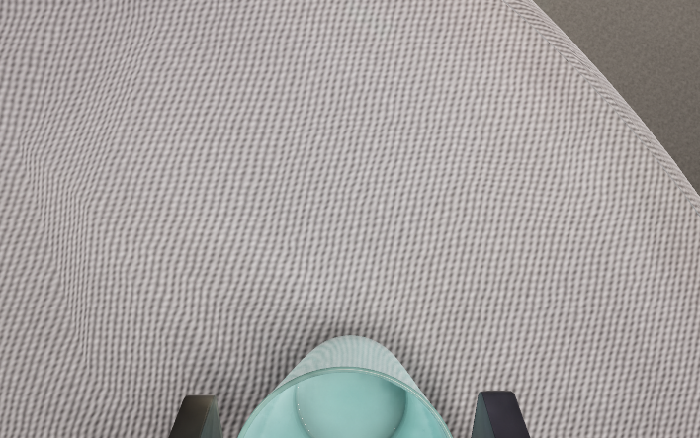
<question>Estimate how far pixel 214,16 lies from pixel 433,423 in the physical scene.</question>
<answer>14.7 cm</answer>
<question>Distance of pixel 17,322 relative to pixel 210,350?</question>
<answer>6.4 cm</answer>
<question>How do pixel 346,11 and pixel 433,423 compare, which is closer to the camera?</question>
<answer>pixel 433,423</answer>
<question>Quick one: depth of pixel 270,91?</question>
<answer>18.9 cm</answer>
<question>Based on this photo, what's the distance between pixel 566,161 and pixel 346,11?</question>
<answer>8.9 cm</answer>
